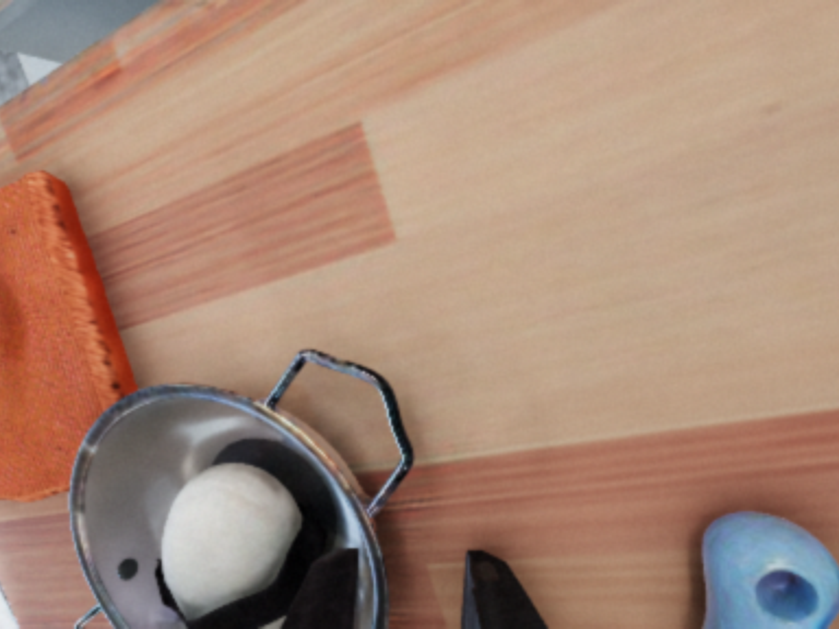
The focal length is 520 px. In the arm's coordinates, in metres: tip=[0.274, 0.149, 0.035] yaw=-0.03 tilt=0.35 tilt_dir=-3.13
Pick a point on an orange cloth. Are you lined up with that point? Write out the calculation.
Orange cloth: pixel (22, 319)
Spot straight below the gripper: (432, 547)
Gap right in the image: about -0.143 m
Gap up in the image: about 0.056 m
Image right, in the arm's axes = (cos(yaw), sin(yaw)) = (cos(-0.03), sin(-0.03)) = (1.000, -0.030)
Image up, in the arm's axes = (-sin(yaw), cos(yaw)) = (0.030, 1.000)
Move = gap right * image right + gap up * image up = -0.143 * (1.000, -0.030) + 0.056 * (0.030, 1.000) = (-0.141, 0.060) m
New position = tip + move = (0.274, 0.149) + (-0.141, 0.060) = (0.133, 0.209) m
Length of the move = sqrt((-0.141)^2 + 0.060^2) = 0.153 m
Lined up (within 0.02 m)? 0.153 >= 0.02, so no
